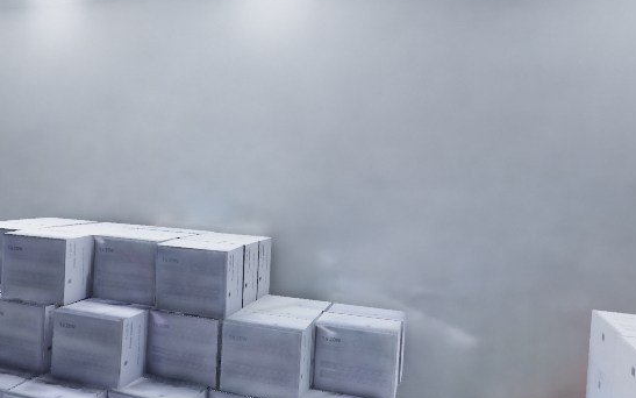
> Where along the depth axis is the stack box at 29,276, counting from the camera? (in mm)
577 millimetres.
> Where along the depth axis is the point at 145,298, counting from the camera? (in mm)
582 millimetres.
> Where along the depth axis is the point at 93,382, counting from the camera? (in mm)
531 millimetres.
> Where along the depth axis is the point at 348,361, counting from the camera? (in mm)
539 millimetres.
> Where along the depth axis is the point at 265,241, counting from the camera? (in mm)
648 millimetres.
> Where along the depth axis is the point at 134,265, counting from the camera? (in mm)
587 millimetres.
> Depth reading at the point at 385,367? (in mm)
529 millimetres.
